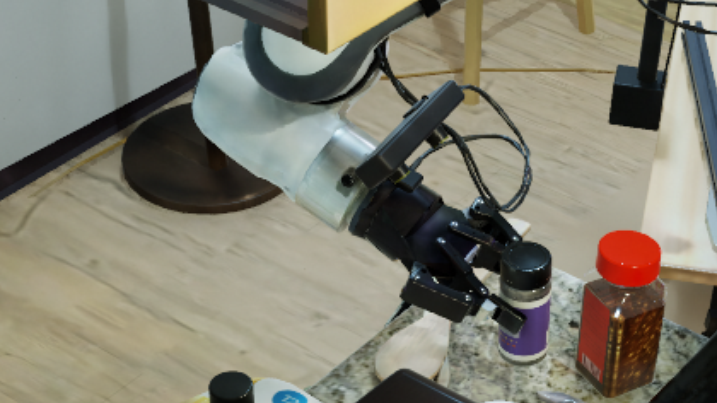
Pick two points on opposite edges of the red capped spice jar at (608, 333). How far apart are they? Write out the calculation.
True size: about 7.2 cm
Opposite edges: (578, 329), (658, 341)
Size in the image = sqrt((658 - 578)^2 + (341 - 329)^2) = 81 px
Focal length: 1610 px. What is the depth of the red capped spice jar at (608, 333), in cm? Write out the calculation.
Depth = focal length * true size / size in the image = 1610 * 7.2 / 81 = 143.1 cm
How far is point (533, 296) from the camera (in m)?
1.38
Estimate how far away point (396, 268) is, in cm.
299.4
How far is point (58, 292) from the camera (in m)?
2.90
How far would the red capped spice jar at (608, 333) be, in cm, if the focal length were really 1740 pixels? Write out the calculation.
Depth = focal length * true size / size in the image = 1740 * 7.2 / 81 = 154.7 cm
